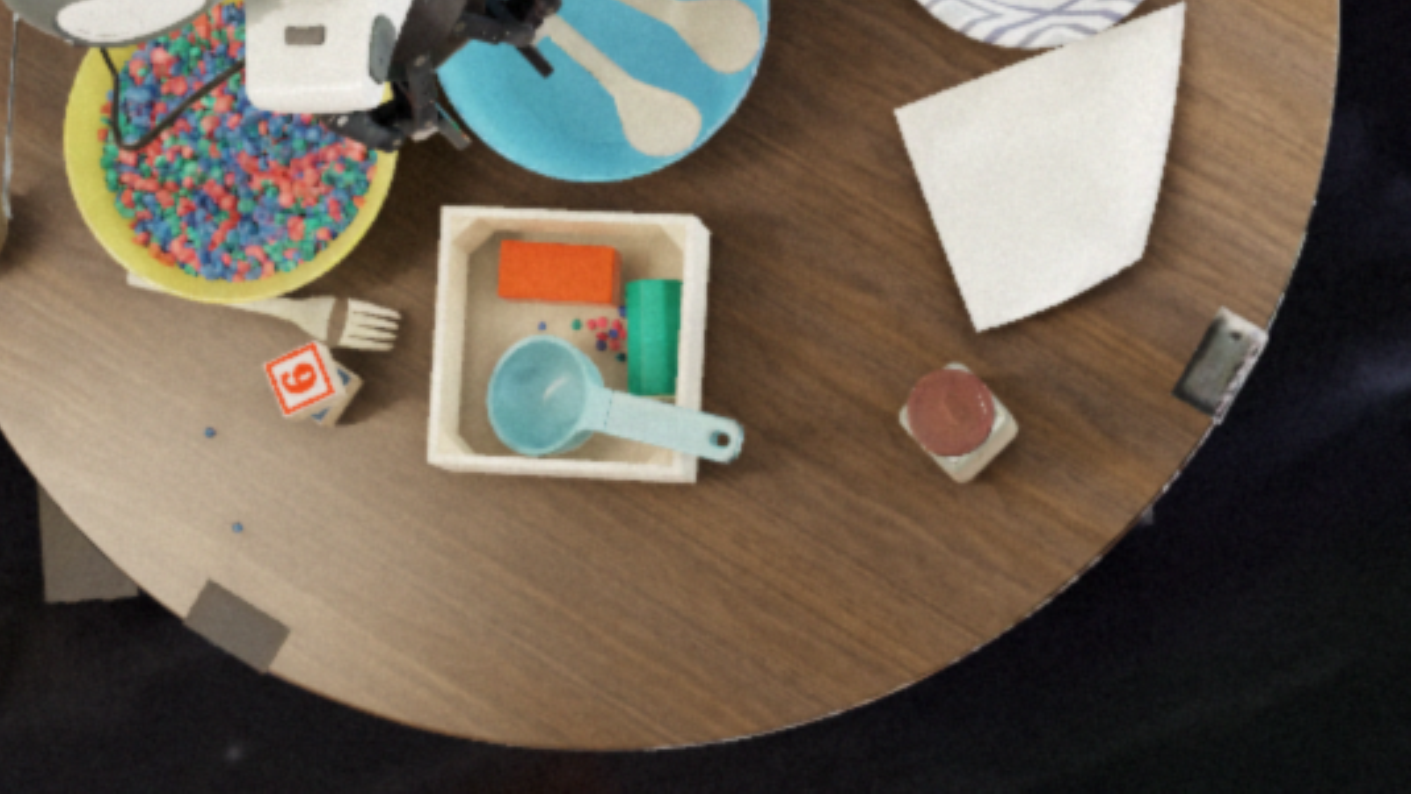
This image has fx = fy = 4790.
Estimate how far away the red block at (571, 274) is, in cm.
245.4
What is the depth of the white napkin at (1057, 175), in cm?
245.2
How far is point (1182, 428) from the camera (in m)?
2.444
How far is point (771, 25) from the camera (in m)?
2.498
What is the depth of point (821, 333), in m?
2.476
